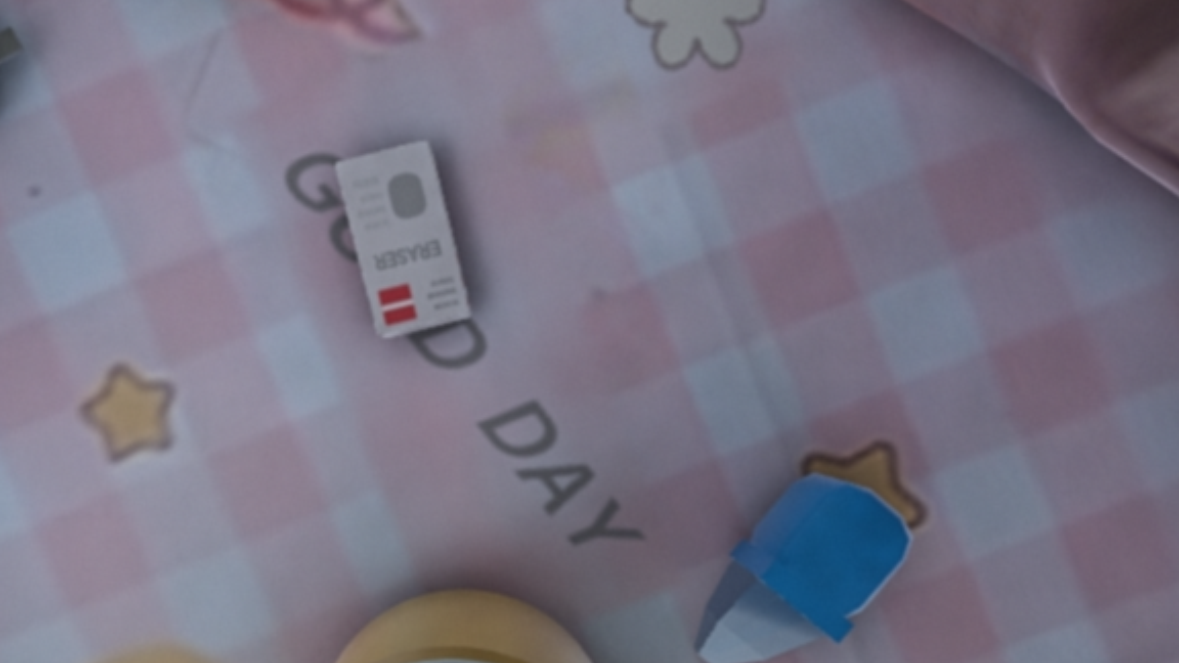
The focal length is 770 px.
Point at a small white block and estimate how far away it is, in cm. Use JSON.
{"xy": [396, 189], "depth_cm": 19.8}
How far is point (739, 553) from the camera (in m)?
0.206
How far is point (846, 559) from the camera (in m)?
0.185
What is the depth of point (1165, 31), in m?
0.154
